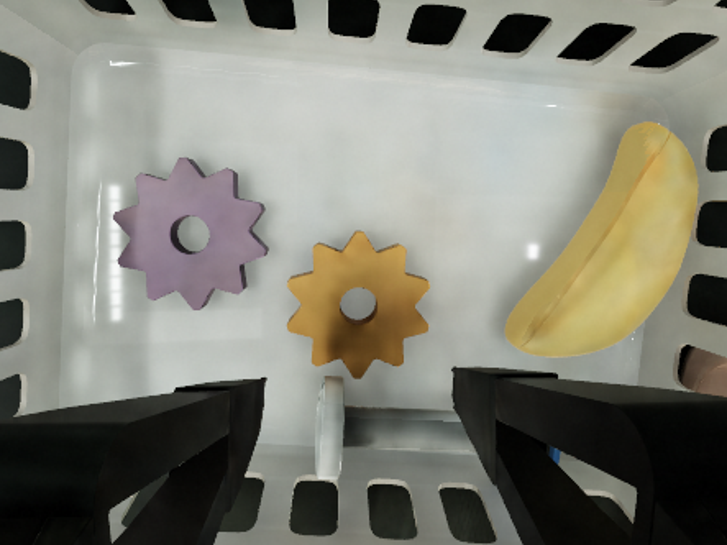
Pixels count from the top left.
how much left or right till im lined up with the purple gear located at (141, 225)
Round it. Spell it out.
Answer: Eight centimetres left
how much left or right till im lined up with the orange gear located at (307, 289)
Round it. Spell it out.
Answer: Two centimetres left
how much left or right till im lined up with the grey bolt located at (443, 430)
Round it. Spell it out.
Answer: Three centimetres right
